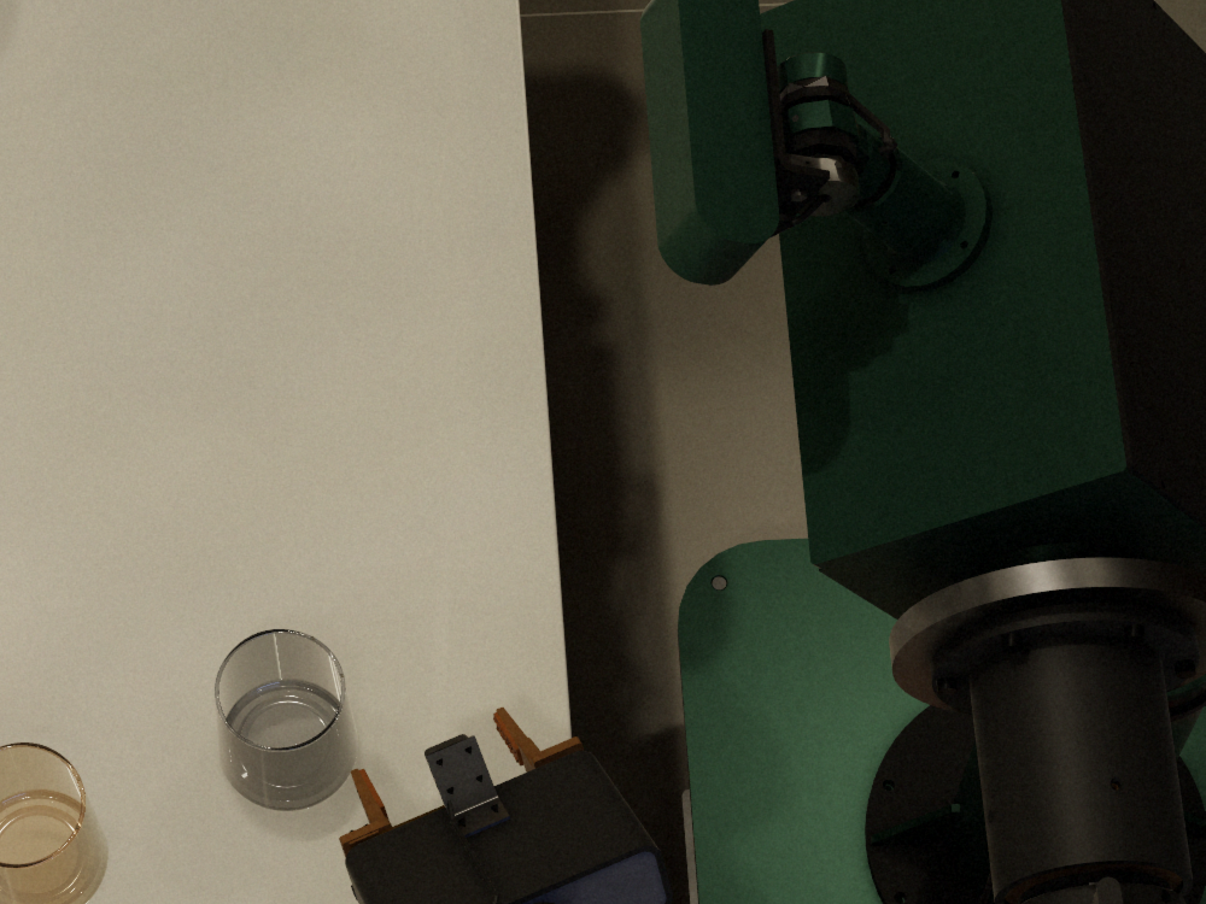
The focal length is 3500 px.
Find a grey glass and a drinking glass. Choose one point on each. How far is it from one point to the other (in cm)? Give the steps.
Grey glass: at (310, 729), depth ≈ 194.2 cm
Drinking glass: at (58, 855), depth ≈ 183.0 cm
Gap in the image plane ≈ 14.0 cm
Depth gap = 194.2 − 183.0 = 11.2 cm
Total distance = √(gap in the image plane² + depth gap²) = √(14.0² + 11.2²) = 17.9 cm
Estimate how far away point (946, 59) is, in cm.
175.3
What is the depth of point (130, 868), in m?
1.919
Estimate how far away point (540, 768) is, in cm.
178.7
